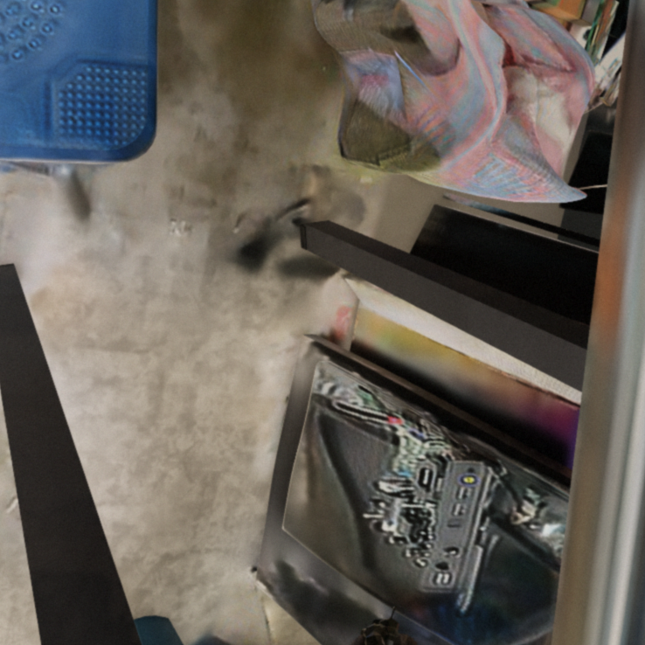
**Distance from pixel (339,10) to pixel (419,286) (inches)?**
17.4 inches

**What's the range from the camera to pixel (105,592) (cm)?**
43.5 centimetres

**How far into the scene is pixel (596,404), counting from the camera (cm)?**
9.5 centimetres

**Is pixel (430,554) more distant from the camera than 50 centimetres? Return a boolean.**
true

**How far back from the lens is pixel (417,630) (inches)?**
44.9 inches

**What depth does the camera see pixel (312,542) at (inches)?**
48.9 inches

